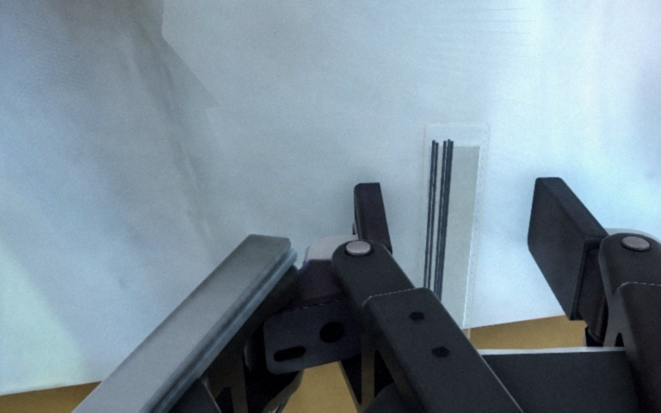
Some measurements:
Input: How far is the flat rectangular strip near (452, 244) from me, looking through this camera (inches)?
Output: About 6.6 in
Input: Which of the spot at (506, 374) and the spot at (113, 319) is at the greater distance from the camera?
Output: The spot at (113, 319)
Input: Distance, the spot at (296, 14) to the flat rectangular strip near (452, 244) (inches)?
Output: About 2.9 in
Input: Determine the distance from the spot at (646, 180) to the spot at (506, 374). (Unit: inches)
Output: About 3.8 in
Input: what is distance of the spot at (296, 14) to the camera
(Unit: inches)
Output: About 5.8 in
Input: distance from camera to the spot at (646, 180) (inches)?
Output: About 6.4 in
